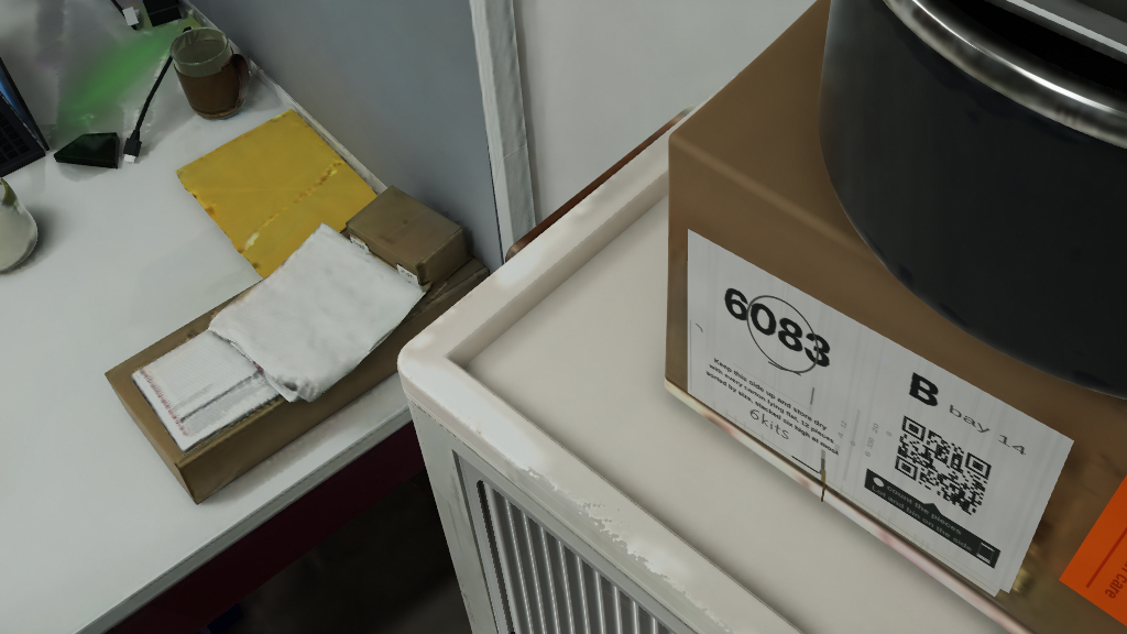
**Question:** Does a 0.13 ft opening suffice to grasp the small carton across its width?
**Answer:** nope

**Question:** Find the depth of the glass.
**Answer:** 6 ft or so.

